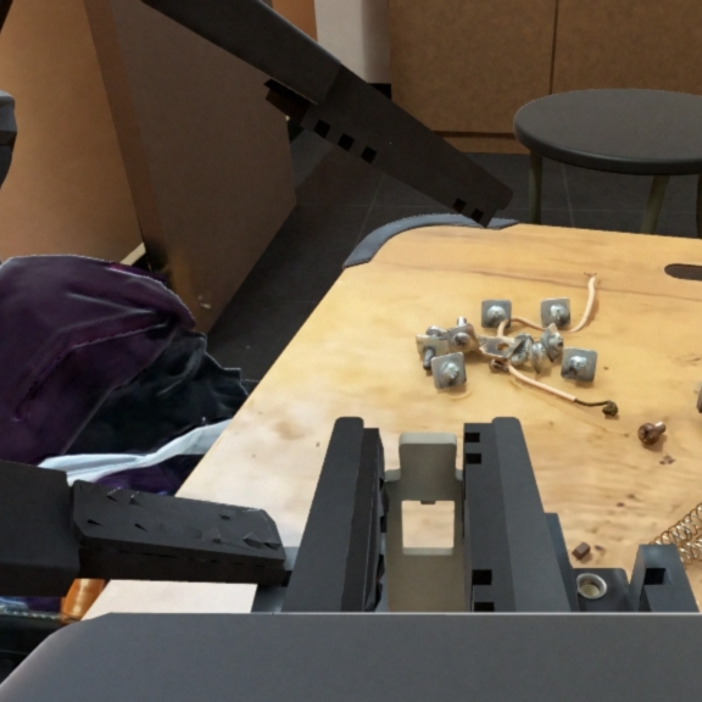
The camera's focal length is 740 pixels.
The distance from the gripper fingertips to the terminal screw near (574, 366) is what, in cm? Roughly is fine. 20 cm from the fingertips.
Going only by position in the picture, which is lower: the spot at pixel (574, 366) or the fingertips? The fingertips are lower in the picture.
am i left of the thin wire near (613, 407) Yes
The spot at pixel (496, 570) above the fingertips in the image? No.
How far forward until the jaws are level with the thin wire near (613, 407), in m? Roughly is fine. Something like 0.14 m.
